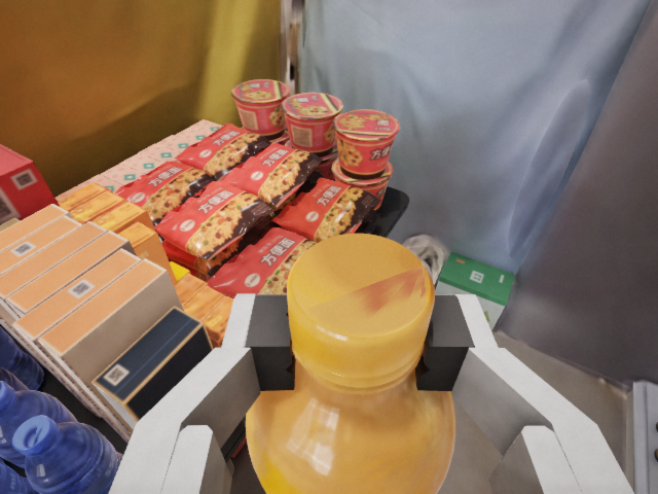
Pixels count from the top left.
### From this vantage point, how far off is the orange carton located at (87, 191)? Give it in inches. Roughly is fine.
Close to 23 inches.

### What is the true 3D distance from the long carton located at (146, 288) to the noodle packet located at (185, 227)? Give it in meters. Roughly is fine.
I get 0.29 meters.

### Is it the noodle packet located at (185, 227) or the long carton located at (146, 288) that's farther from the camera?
Probably the noodle packet.

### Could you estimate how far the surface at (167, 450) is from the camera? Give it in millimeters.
It's roughly 63 millimeters from the lens.

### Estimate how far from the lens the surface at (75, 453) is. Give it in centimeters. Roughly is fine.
Its depth is about 37 centimeters.

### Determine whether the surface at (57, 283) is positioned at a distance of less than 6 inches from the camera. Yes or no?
no

